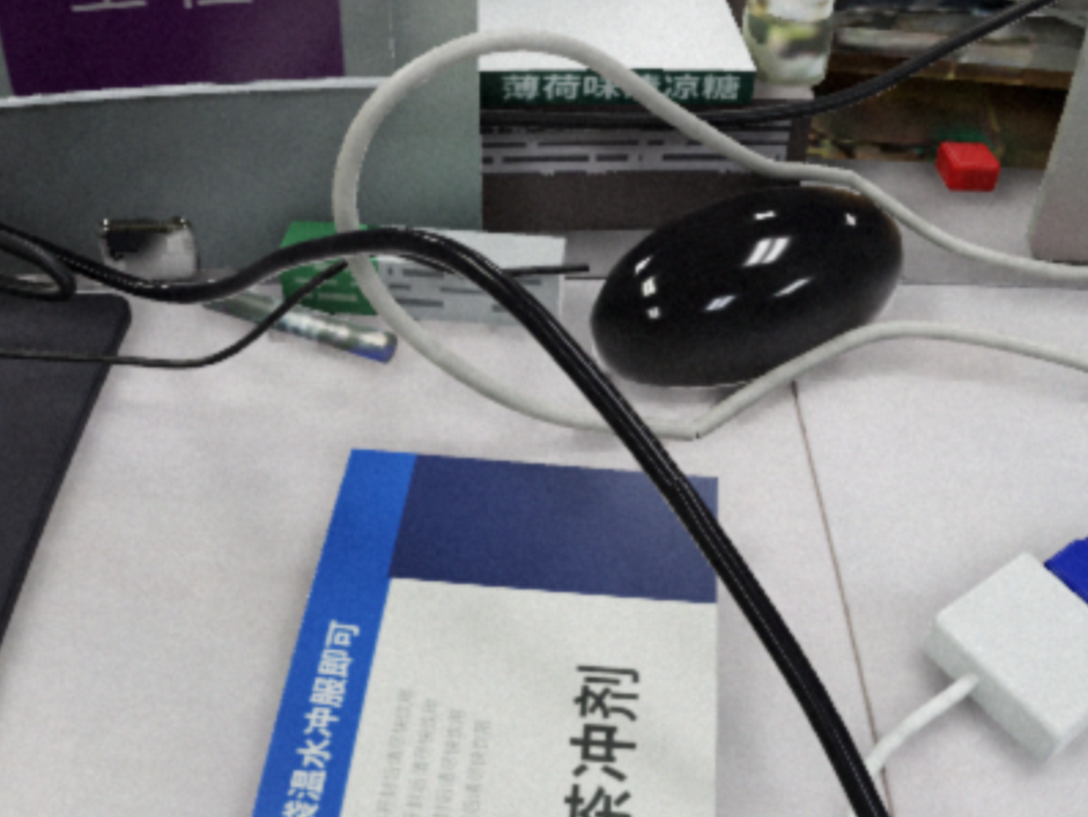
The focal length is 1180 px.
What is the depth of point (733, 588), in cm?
23.0
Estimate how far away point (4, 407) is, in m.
0.326
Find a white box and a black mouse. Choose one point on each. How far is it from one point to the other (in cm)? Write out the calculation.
White box: at (480, 744), depth: about 24.8 cm
Black mouse: at (716, 281), depth: about 34.4 cm
Difference in the image plane: about 12.5 cm
Depth difference = 34.4 - 24.8 = 9.6 cm
Straight-line distance = sqrt(difference in the image plane^2 + depth difference^2) = sqrt(12.5^2 + 9.6^2) = 15.8 cm
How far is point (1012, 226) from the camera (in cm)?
44.9
